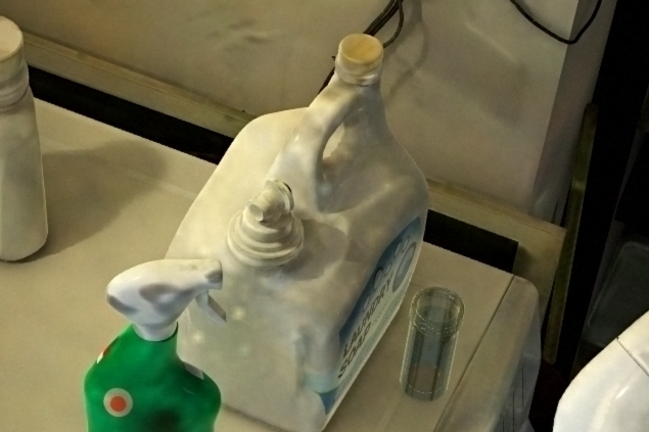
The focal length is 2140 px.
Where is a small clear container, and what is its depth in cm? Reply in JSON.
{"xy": [431, 362], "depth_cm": 182.1}
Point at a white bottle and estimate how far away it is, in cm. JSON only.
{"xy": [3, 202], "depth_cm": 185.8}
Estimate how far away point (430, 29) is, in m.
1.97
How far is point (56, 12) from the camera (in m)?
2.14
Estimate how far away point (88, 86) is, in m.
2.17
